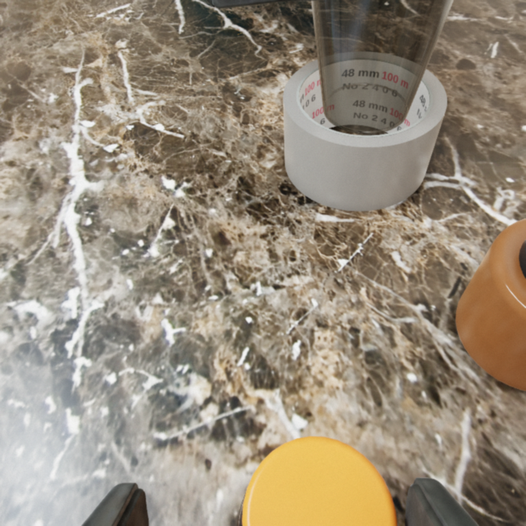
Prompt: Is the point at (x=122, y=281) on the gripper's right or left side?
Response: left

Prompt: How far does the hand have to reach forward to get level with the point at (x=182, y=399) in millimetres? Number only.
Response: 99

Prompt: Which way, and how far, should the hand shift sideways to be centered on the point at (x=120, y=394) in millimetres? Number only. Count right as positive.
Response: -73

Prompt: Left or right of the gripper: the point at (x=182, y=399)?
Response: left

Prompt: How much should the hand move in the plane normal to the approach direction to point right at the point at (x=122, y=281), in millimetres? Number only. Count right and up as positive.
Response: -85, -31

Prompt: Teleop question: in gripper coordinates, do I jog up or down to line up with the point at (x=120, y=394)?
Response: down

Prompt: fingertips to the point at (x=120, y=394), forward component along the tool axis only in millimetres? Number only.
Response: 102

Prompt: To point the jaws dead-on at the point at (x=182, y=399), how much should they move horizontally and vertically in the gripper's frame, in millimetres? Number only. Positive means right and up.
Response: -42, -63

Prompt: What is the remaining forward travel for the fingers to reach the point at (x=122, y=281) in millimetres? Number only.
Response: 161

